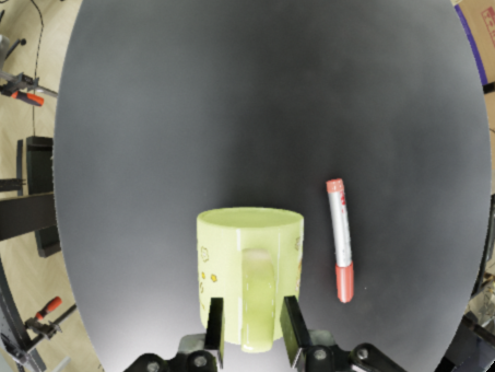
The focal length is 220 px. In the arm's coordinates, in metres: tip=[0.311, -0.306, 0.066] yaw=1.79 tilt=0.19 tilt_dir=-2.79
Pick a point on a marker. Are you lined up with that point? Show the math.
Marker: at (336, 195)
Spot straight below the gripper: (252, 291)
Offset right in the picture ≈ 0.083 m
Offset up in the picture ≈ 0.054 m
Picture right, in the arm's axes = (cos(yaw), sin(yaw)) = (cos(1.79), sin(1.79)) = (-0.217, 0.976)
Picture up, in the arm's axes = (-sin(yaw), cos(yaw)) = (-0.976, -0.217)
Move = offset right * picture right + offset up * picture up = 0.083 * (-0.217, 0.976) + 0.054 * (-0.976, -0.217) = (-0.071, 0.069) m
Goal = tip + move = (0.311, -0.306) + (-0.071, 0.069) = (0.240, -0.237) m
Distance to move = sqrt((-0.071)^2 + 0.069^2) = 0.099 m
Lined up (within 0.02 m)? 0.099 >= 0.02, so no
